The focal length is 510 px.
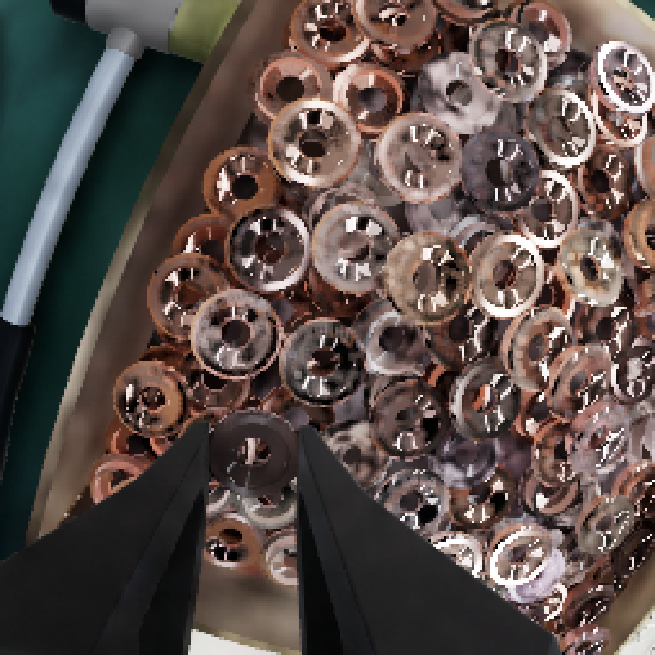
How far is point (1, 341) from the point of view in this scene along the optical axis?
0.492 ft

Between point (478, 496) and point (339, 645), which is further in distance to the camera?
point (478, 496)

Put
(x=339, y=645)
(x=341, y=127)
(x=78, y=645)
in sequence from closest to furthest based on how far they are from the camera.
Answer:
(x=78, y=645) < (x=339, y=645) < (x=341, y=127)

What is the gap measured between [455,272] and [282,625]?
0.349 ft

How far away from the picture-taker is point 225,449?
0.353 feet

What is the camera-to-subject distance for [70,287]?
169mm

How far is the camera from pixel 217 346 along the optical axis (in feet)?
0.38

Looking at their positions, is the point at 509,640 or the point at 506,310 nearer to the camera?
the point at 509,640

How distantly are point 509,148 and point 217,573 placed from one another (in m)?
0.14

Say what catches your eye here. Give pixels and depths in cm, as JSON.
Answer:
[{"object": "small round fitting", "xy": [230, 429], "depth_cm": 10.6}, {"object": "metal fitting", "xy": [640, 96], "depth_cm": 10.7}, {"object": "metallic eyelet", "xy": [452, 272], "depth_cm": 11.5}]

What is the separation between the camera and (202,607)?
0.12 metres

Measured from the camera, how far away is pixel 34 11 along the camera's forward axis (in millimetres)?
148

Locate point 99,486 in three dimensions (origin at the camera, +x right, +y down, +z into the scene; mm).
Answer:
(-67, 48, 137)

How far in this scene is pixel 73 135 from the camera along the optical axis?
143mm

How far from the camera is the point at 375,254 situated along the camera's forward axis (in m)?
0.12

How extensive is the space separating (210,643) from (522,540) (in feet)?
0.33

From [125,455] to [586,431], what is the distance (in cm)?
12.5

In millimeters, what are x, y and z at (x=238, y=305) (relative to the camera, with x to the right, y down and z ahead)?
(-20, -5, 115)
